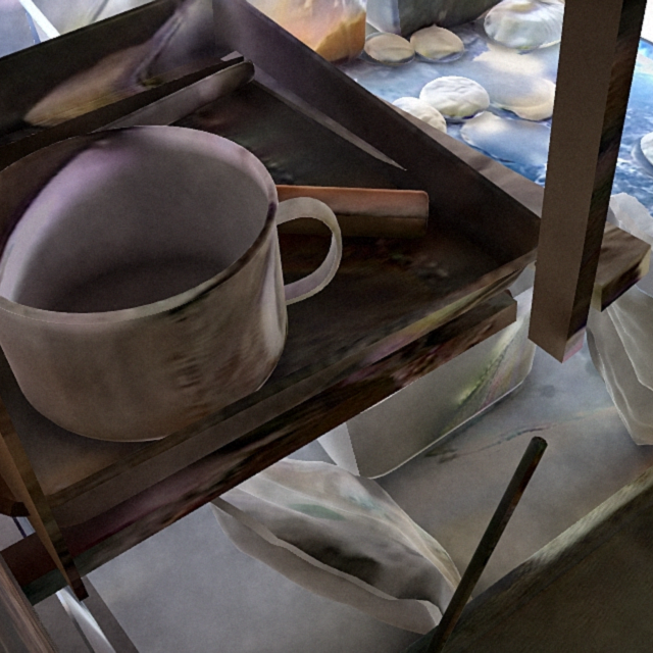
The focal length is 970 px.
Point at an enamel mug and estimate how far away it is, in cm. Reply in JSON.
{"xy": [107, 297], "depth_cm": 50.5}
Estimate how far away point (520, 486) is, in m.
0.425
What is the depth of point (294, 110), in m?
0.640
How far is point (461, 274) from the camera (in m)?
0.521
